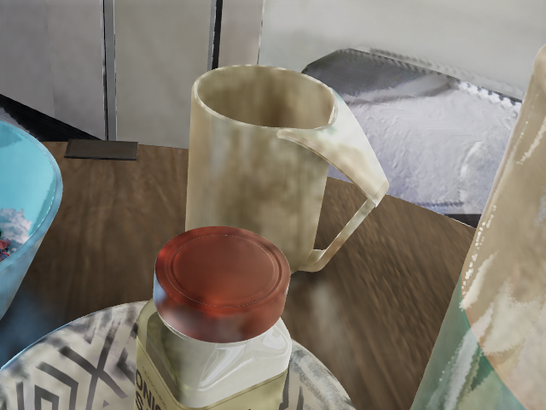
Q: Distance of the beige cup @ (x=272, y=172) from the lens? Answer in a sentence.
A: The camera sees the beige cup @ (x=272, y=172) at a depth of 32cm.
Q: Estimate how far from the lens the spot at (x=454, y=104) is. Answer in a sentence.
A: The spot at (x=454, y=104) appears at a camera distance of 139cm.
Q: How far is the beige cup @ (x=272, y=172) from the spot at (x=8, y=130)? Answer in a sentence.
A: The direct distance between the beige cup @ (x=272, y=172) and the spot at (x=8, y=130) works out to 15cm.
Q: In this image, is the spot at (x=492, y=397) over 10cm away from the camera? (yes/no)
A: yes
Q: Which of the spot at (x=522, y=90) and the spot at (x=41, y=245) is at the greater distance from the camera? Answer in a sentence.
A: Comparing how far the spot at (x=522, y=90) and the spot at (x=41, y=245) are from the camera, the farther is the spot at (x=522, y=90).
